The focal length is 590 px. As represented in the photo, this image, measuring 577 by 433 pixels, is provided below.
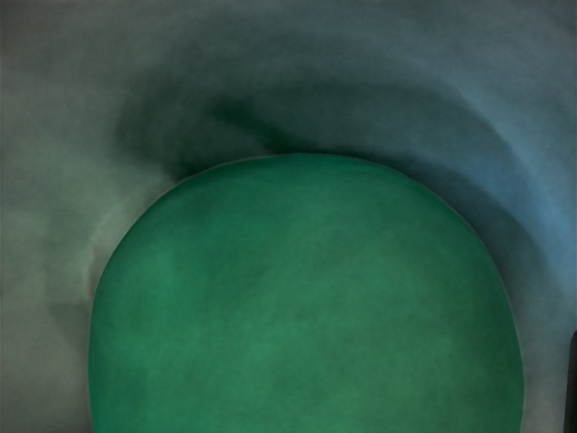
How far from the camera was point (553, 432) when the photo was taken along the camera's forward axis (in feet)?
0.358

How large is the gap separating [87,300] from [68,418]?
2.6 cm

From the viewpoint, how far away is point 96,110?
0.092 metres

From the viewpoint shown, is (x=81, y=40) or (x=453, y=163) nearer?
(x=81, y=40)

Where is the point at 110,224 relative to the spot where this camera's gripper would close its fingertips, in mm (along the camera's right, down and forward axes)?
(-31, -21, 25)

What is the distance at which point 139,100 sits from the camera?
3.67 inches

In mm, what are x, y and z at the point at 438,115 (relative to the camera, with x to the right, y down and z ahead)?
(23, -15, 91)

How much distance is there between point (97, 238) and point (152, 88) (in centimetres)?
3.6

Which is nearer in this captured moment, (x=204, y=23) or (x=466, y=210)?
(x=204, y=23)

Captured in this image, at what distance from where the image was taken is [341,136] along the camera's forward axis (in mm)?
102

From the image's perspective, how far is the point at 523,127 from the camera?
0.084m

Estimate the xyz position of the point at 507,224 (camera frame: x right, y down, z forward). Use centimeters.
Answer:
(3.7, 0.1, 10.1)

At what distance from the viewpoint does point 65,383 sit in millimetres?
122

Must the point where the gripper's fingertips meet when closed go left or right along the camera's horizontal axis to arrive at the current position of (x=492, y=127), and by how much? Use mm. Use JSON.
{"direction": "right", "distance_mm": 33}

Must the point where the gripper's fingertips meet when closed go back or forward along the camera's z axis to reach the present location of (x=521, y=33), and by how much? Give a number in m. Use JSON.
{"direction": "back", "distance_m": 0.021}

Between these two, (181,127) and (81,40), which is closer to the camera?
(81,40)

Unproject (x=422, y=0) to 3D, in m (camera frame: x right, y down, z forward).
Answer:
(0.015, -0.025, 0.067)

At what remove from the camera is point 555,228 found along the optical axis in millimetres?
95

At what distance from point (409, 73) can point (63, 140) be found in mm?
55

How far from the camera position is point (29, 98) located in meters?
0.085

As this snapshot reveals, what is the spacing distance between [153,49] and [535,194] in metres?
0.062

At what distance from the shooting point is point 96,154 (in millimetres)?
100

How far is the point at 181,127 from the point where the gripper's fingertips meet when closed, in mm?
43

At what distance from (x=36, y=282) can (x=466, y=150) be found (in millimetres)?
82
